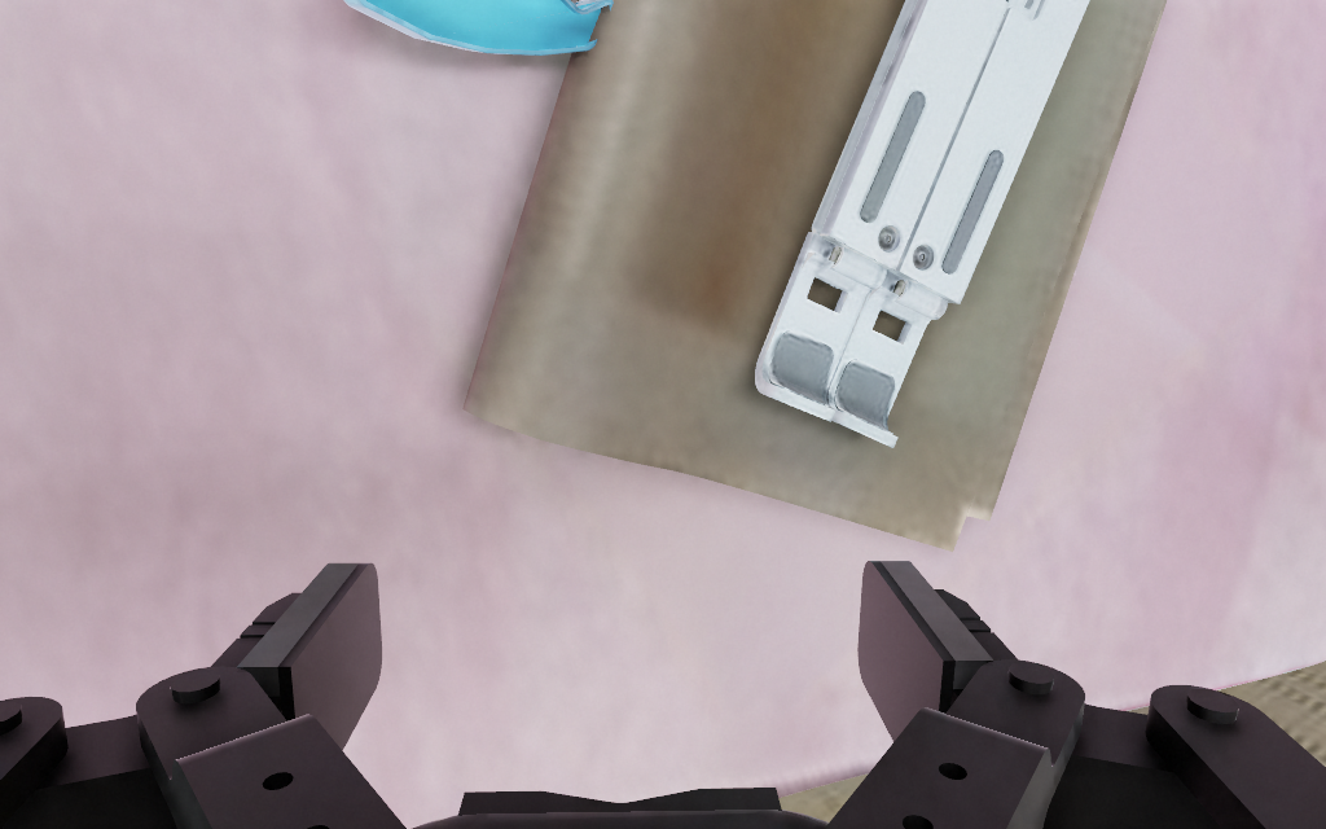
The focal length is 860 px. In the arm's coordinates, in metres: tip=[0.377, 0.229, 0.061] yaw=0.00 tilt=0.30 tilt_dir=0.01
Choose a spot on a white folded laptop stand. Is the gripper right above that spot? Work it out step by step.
White folded laptop stand: at (914, 226)
Going straight down, the gripper lands at: (495, 423)
Offset right in the picture ≈ 0.142 m
Offset up in the picture ≈ 0.066 m
Picture right, in the arm's axes = (cos(yaw), sin(yaw)) = (cos(0.00), sin(0.00)) = (1.000, 0.000)
Picture up, in the arm's axes = (-sin(yaw), cos(yaw)) = (0.000, 1.000)
Move = offset right × picture right + offset up × picture up = 0.142 × (1.000, 0.000) + 0.066 × (0.000, 1.000) = (0.142, 0.066) m
New position = tip + move = (0.377, 0.229) + (0.142, 0.066) = (0.519, 0.295) m
Length of the move = √(0.142² + 0.066²) = 0.157 m
Lined up (within 0.02 m)? 0.157 ≥ 0.02, so no
